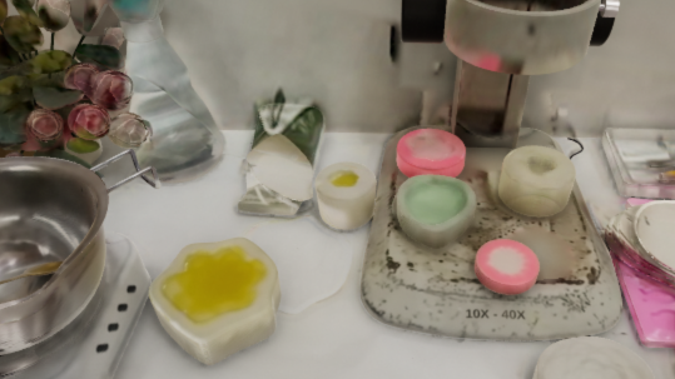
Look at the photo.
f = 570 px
- Which sits closer to the camera, the green container located at (x=421, y=215) or the spray bottle located at (x=189, y=140), in this frame?
- The green container.
- What is the Euclidean distance between the flower-shaped block located at (x=234, y=313) and the spray bottle located at (x=189, y=140)?
- 0.192 meters.
- Is the cream mould located at (x=552, y=178) small enough across to fit a 0.095 meters opening? Return a boolean.
- True
